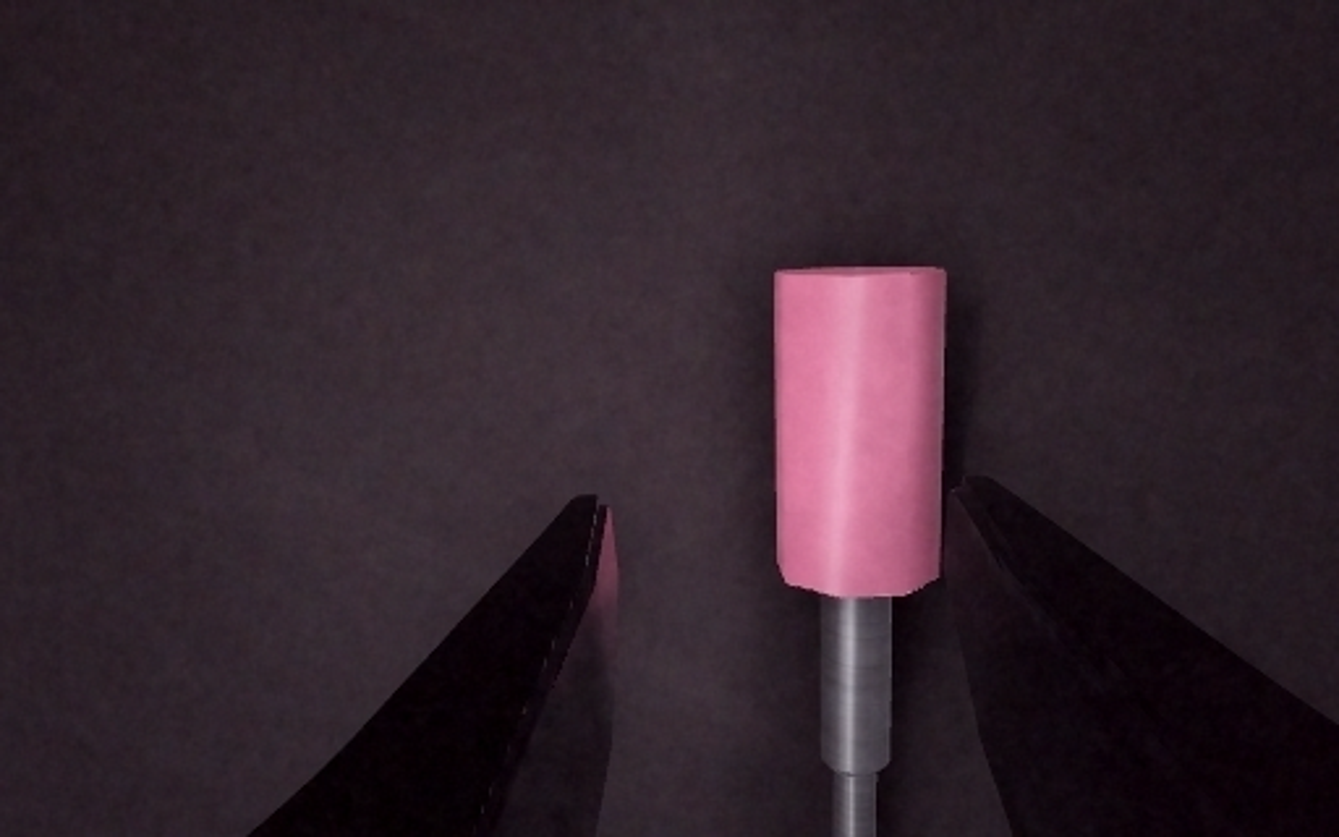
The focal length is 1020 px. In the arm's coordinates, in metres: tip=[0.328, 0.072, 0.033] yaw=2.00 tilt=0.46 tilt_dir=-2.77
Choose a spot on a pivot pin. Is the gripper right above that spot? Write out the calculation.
Pivot pin: pixel (877, 372)
Spot straight below the gripper: (727, 483)
Gap right in the image: about 0.013 m
Gap up in the image: about 0.014 m
Image right, in the arm's axes = (cos(yaw), sin(yaw)) = (cos(2.00), sin(2.00)) = (-0.416, 0.909)
Image up, in the arm's axes = (-sin(yaw), cos(yaw)) = (-0.909, -0.416)
Move = gap right * image right + gap up * image up = 0.013 * (-0.416, 0.909) + 0.014 * (-0.909, -0.416) = (-0.018, 0.006) m
Goal = tip + move = (0.328, 0.072) + (-0.018, 0.006) = (0.310, 0.078) m
Length of the move = sqrt((-0.018)^2 + 0.006^2) = 0.019 m
Lined up (within 0.02 m)? 0.019 < 0.02, so yes
